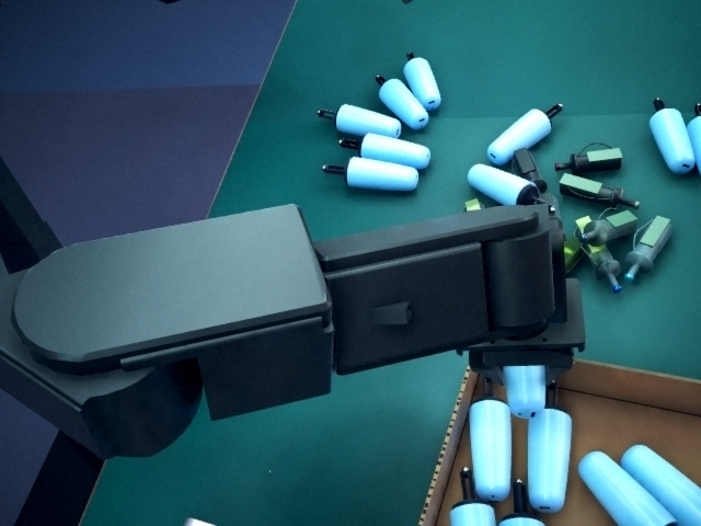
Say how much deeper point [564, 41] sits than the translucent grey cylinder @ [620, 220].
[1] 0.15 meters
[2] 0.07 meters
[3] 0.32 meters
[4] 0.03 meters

3

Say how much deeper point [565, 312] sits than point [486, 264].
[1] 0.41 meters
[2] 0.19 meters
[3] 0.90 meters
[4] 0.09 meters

4

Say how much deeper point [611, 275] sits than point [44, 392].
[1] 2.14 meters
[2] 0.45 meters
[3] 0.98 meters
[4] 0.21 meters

2

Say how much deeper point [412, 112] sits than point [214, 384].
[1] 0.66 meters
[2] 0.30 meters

1

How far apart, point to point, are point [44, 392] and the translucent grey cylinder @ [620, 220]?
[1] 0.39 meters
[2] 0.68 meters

2

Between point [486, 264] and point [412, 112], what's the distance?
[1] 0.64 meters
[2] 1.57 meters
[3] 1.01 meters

1

